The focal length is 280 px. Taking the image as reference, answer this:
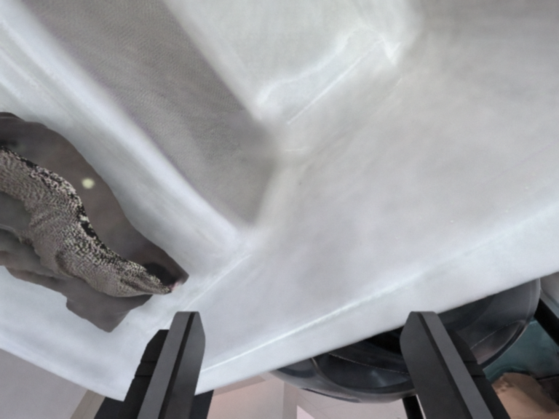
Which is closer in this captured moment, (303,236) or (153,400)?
(153,400)

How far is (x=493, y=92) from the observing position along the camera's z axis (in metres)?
0.20

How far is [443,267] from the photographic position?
0.15 metres

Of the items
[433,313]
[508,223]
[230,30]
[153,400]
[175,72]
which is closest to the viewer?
[153,400]

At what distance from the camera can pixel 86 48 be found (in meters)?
0.22

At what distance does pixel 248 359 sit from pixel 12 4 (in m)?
0.29

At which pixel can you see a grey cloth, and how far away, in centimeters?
[68,245], 19.0 centimeters

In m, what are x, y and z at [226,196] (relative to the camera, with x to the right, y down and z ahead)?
(-0.050, -0.013, 0.270)

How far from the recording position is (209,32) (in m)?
0.35

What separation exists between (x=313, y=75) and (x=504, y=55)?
0.22 m

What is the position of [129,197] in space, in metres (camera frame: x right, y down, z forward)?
(-0.125, -0.010, 0.237)

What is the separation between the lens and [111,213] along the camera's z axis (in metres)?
0.20

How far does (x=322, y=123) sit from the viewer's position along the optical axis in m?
0.38

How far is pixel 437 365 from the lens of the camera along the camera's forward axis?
81mm

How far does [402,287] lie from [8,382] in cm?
140.1

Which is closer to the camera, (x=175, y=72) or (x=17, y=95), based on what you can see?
(x=17, y=95)

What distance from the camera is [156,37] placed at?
289 mm

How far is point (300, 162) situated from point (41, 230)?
10.70 inches
